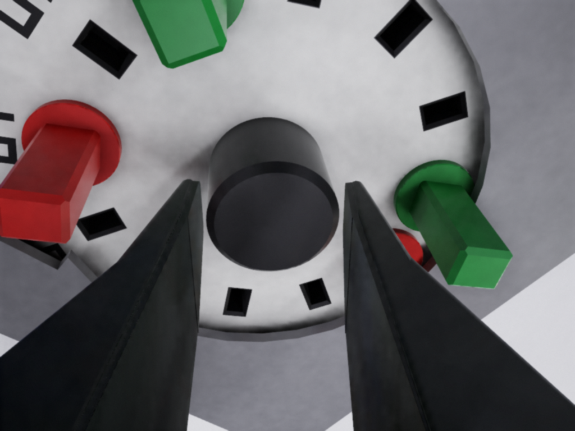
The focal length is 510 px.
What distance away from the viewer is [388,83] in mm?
142

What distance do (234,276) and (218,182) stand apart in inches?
2.25

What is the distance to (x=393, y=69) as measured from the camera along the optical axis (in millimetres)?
139

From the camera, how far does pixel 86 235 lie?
160 mm

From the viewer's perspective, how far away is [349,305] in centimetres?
9.0

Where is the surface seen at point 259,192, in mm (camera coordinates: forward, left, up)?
(124, 7, 5)

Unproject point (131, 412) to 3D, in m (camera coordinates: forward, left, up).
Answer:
(0.061, 0.018, -0.023)

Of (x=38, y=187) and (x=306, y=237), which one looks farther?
(x=306, y=237)

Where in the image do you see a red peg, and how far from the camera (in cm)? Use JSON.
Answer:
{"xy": [55, 176], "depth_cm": 11.5}

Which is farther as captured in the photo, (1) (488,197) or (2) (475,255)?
(1) (488,197)

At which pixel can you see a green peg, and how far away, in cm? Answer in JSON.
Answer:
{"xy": [428, 202], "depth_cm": 15.0}

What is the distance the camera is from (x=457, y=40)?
0.137 metres

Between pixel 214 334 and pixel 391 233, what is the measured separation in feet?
0.380

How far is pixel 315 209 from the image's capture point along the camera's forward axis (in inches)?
5.05

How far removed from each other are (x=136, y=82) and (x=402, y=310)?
0.333 feet

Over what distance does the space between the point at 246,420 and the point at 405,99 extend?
13.9 cm

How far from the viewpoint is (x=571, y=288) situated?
24.8 cm

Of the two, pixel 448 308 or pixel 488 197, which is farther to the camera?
pixel 488 197

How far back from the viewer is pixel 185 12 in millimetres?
90
